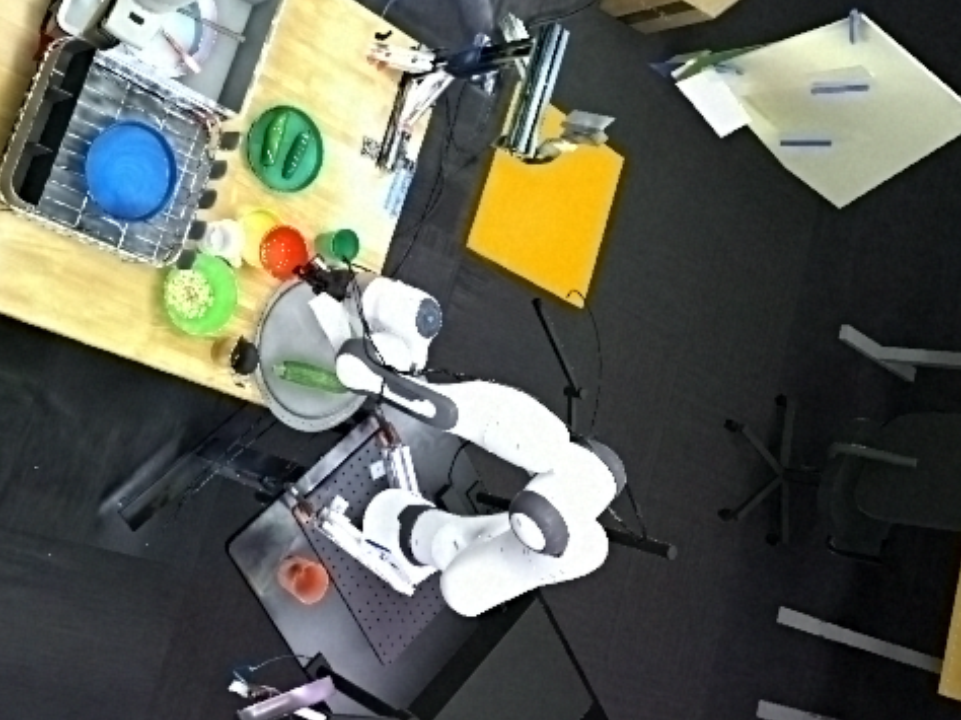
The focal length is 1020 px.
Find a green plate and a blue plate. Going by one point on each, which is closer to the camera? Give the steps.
Green plate: pixel (311, 161), depth ≈ 220.9 cm
Blue plate: pixel (128, 155), depth ≈ 188.8 cm
Compare the depths: 188.8 < 220.9
Closer: blue plate
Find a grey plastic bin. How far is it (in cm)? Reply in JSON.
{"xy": [226, 98], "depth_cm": 205.3}
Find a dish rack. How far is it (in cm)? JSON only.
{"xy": [108, 61], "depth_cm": 186.0}
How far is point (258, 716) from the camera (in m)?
1.600
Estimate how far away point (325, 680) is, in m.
1.675
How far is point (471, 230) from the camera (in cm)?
346.9
